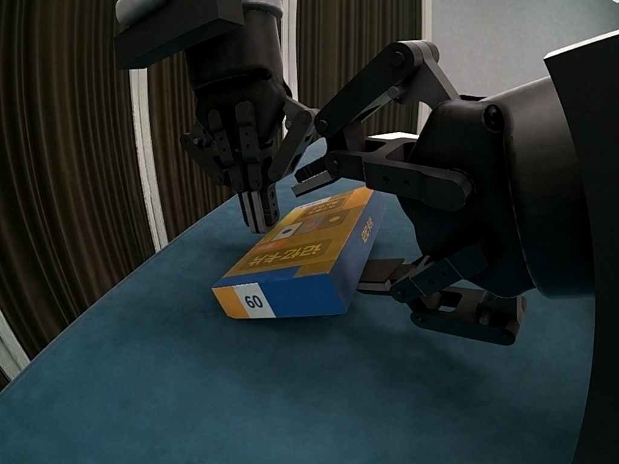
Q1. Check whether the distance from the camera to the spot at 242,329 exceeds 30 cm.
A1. No.

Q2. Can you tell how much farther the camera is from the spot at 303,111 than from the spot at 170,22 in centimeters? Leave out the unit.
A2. 6.4

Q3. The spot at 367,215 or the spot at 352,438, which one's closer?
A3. spot at 352,438

